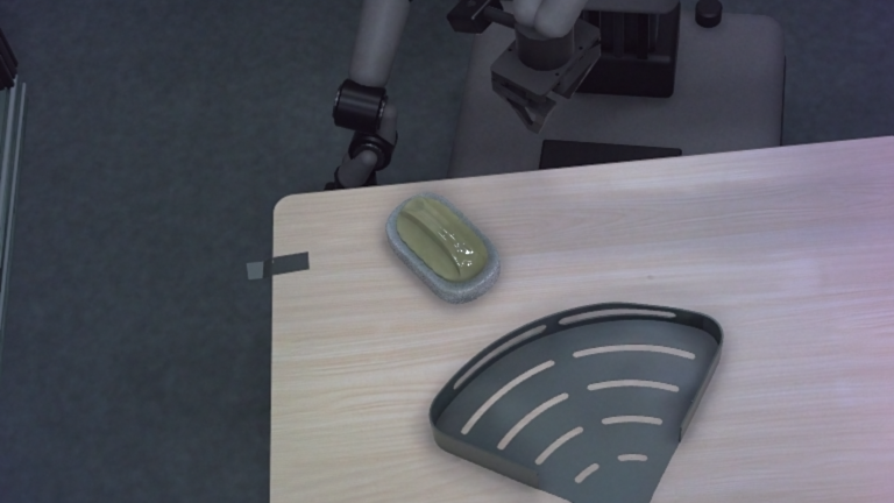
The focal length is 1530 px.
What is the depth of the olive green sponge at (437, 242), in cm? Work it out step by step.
Physical size ≈ 13.0 cm
Opposite edges: (399, 205), (486, 291)
Size in the image = √((486 - 399)² + (291 - 205)²) = 122 px
Depth = focal length · physical size / size in the image = 1530 · 13.0 / 122 = 163.0 cm
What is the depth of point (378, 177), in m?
2.470
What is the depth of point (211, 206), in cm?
246.9
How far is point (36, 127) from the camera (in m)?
2.597
